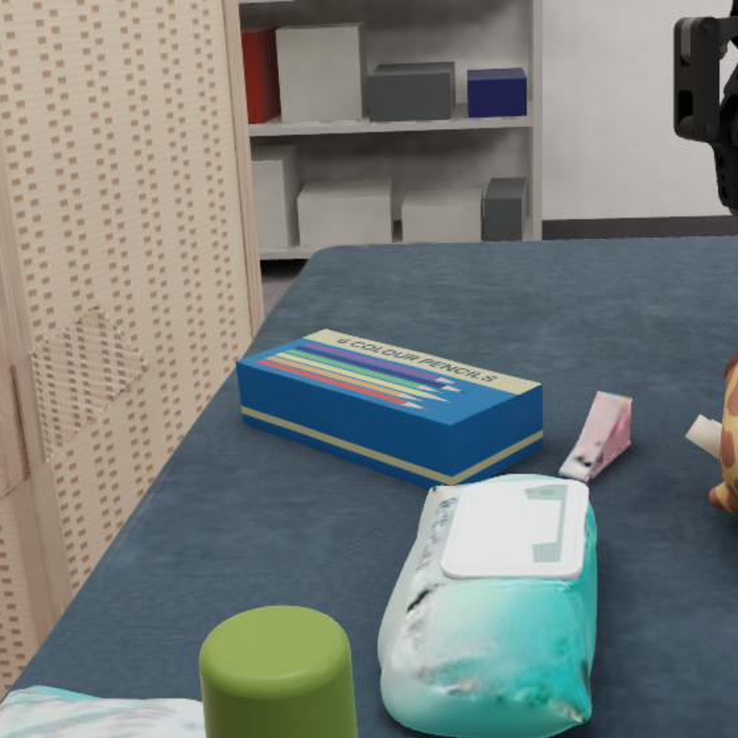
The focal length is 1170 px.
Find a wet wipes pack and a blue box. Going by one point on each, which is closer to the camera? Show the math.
Wet wipes pack: at (477, 662), depth ≈ 52.8 cm
Blue box: at (402, 435), depth ≈ 77.9 cm
Comparison: 52.8 < 77.9
Closer: wet wipes pack
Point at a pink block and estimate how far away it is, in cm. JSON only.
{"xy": [607, 417], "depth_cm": 80.2}
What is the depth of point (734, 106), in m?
0.602
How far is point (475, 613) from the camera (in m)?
0.544
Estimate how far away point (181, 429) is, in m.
1.758
